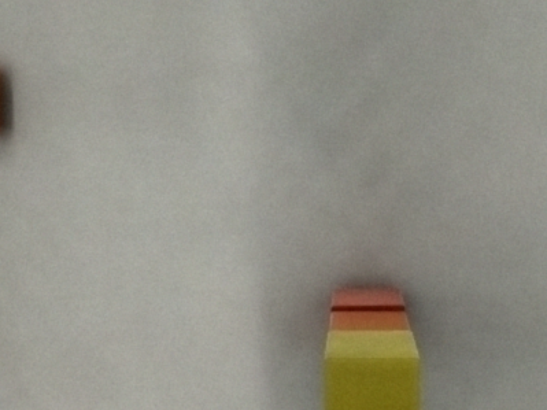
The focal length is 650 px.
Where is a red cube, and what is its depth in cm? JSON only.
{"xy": [372, 302], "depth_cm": 22.8}
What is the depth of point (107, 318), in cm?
24.9
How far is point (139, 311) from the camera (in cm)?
24.9
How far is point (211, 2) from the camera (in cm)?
24.2
